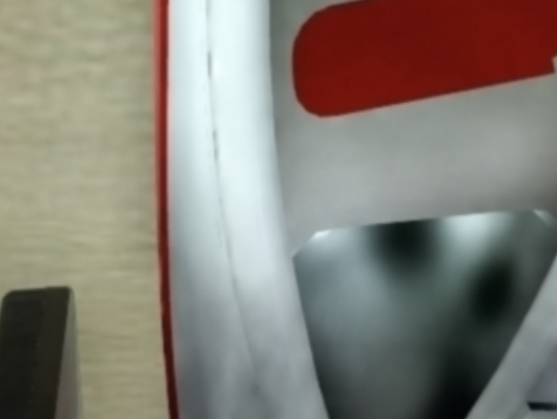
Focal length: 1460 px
Pixel (466, 181) lies at roughly 0.171 m from the camera.
The camera sees pixel (232, 284) at a depth of 0.116 m.
Taking depth into account, pixel (195, 318) and pixel (336, 358) are 0.022 m apart.
Checking pixel (495, 279) against pixel (53, 270), the one with less depth is pixel (495, 279).
From the lens, pixel (336, 358) is about 0.142 m away.
The camera's distance to pixel (139, 191) comes out to 0.185 m.
The distance between the lens and pixel (195, 318) is 0.125 m.
